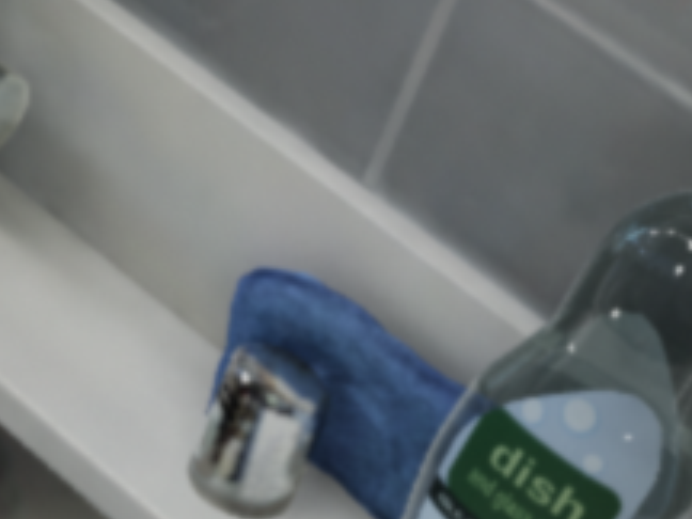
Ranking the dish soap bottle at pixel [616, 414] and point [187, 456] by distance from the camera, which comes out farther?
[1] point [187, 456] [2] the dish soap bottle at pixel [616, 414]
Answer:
[1] point [187, 456]
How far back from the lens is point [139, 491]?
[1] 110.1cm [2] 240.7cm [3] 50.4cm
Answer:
[3] 50.4cm
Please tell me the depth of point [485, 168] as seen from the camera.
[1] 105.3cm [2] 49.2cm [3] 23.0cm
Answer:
[2] 49.2cm
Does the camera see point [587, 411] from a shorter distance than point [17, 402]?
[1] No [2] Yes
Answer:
[2] Yes
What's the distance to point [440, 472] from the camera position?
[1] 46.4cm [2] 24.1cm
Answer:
[1] 46.4cm
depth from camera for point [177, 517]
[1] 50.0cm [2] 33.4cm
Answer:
[1] 50.0cm
